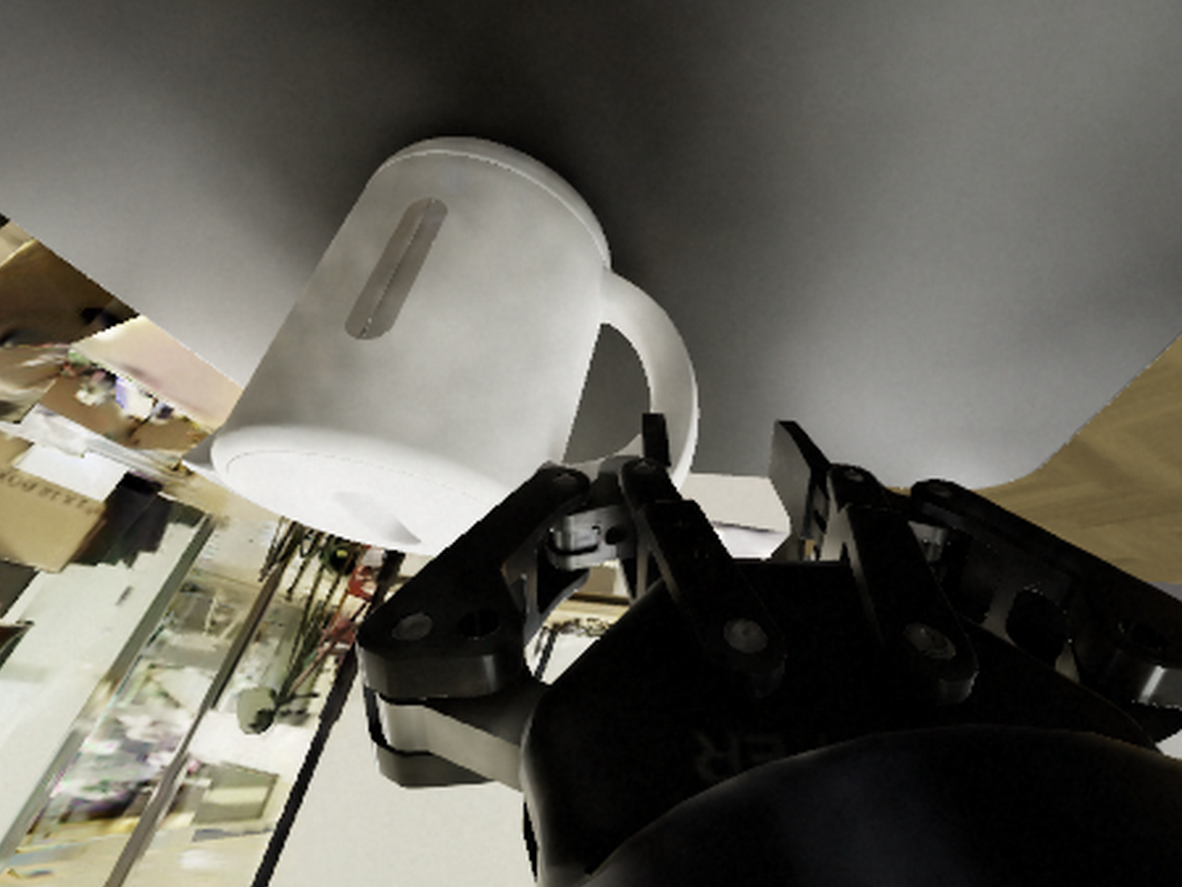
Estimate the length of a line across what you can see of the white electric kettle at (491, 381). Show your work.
True size ≈ 17.9 cm
Endpoints: (380, 547), (599, 223)
Apparent size = √((599 − 380)² + (547 − 223)²) = 391 px
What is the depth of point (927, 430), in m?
0.380
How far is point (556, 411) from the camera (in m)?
0.210
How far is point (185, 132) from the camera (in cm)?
25.7
